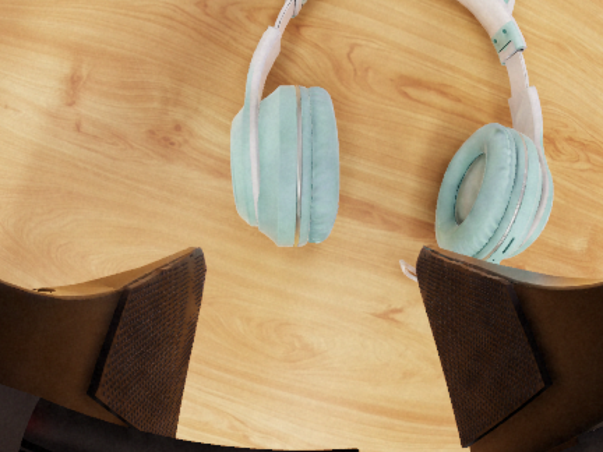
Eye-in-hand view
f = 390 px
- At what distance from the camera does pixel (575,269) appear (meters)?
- Roughly 0.279 m.
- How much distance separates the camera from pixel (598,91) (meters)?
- Roughly 0.267 m.
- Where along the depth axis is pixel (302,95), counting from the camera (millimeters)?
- Roughly 188 mm.
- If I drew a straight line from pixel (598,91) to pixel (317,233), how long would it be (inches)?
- Roughly 11.5 in.
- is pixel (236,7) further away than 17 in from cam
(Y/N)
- N.
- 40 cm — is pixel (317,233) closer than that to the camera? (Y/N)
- Y.
